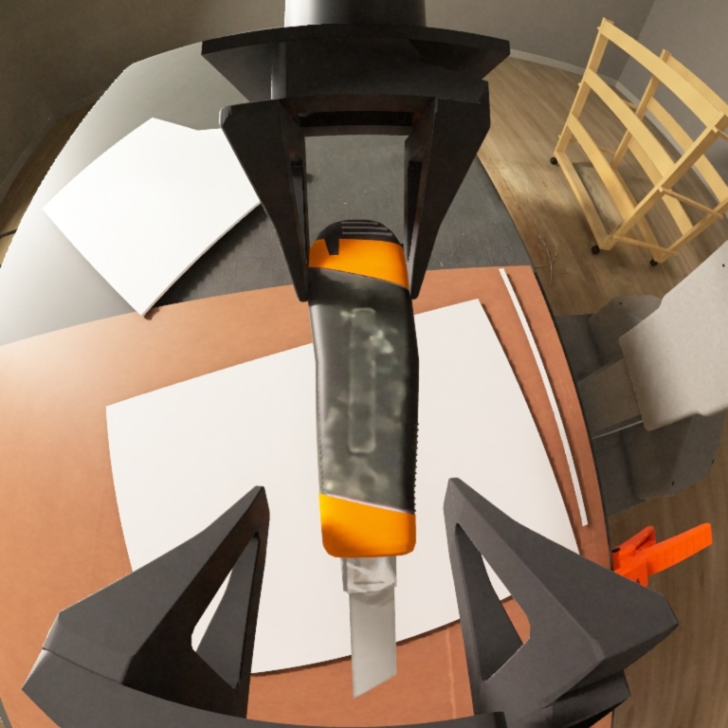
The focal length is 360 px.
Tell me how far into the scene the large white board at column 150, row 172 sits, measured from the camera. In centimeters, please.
31.1 cm

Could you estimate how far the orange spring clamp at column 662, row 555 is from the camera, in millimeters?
174 mm

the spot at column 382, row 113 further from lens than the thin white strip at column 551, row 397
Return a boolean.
False

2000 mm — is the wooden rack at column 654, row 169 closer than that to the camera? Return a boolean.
True

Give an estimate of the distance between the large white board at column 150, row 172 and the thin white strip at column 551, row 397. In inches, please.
17.7 in

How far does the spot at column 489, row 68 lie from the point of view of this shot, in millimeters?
95 mm

